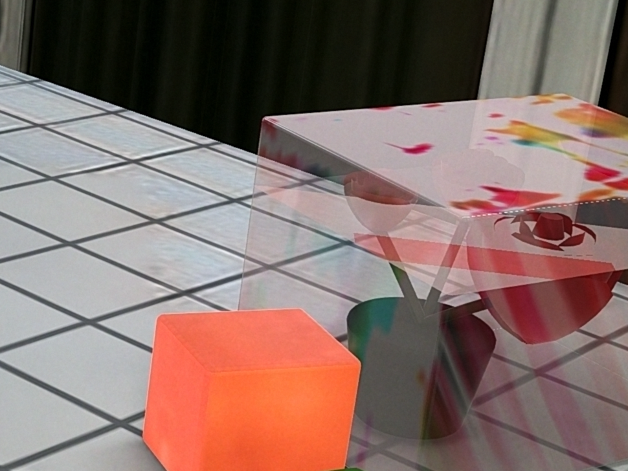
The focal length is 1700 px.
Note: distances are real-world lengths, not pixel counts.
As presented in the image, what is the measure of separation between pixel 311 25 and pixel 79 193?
0.517 metres

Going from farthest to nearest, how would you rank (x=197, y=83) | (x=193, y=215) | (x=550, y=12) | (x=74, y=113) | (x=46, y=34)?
(x=46, y=34) → (x=197, y=83) → (x=550, y=12) → (x=74, y=113) → (x=193, y=215)

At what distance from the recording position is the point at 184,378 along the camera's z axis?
1.220 ft

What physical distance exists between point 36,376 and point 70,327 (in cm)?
3.4

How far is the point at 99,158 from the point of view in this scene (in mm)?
598

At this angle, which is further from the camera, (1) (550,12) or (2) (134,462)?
(1) (550,12)

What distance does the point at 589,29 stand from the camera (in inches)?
36.19

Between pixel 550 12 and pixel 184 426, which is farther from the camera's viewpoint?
pixel 550 12

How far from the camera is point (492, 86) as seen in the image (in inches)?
37.69

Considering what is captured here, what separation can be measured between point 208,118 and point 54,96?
47.4cm

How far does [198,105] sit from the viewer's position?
1145 millimetres

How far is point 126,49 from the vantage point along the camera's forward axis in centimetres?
118.7

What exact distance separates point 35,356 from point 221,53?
0.706m

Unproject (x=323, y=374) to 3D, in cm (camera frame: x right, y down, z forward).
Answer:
(0.2, 3.1, 37.3)

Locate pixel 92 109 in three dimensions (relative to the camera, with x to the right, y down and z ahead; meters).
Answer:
(-0.086, -0.049, 0.657)

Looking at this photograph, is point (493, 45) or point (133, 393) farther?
point (493, 45)

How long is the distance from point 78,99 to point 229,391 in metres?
0.324

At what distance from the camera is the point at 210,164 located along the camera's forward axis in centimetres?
61.0

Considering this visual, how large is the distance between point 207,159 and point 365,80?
1.410ft

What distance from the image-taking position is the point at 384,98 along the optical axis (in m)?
1.026

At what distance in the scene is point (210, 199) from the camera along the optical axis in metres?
0.572

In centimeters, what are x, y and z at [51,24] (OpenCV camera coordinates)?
(-19.3, -15.5, 124.5)

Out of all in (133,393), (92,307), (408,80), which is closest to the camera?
(133,393)
